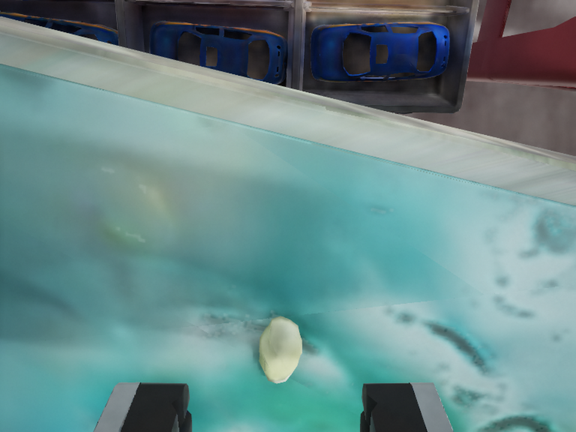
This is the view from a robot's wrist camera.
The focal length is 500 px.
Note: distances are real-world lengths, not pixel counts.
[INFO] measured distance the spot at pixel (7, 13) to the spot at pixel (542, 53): 50.3cm
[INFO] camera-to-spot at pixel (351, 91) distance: 49.0cm
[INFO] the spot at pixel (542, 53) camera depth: 49.0cm
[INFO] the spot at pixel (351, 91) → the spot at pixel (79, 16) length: 26.5cm
